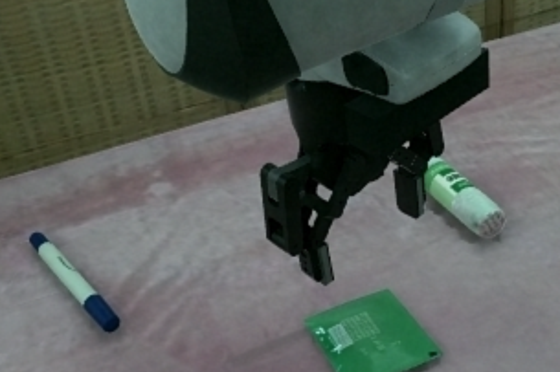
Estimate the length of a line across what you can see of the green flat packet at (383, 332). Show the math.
True span: about 8.4 cm
Opposite edges: (327, 357), (414, 319)
Apparent span = sqrt((414 - 327)^2 + (357 - 319)^2) = 95 px
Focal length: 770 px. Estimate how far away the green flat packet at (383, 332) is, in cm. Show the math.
Depth = focal length * true span / apparent span = 770 * 8.4 / 95 = 68.1 cm
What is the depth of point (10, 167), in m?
1.259
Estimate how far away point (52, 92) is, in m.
1.219
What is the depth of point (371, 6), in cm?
30.5
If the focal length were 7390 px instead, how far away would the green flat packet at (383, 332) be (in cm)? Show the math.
Depth = focal length * true span / apparent span = 7390 * 8.4 / 95 = 653.4 cm
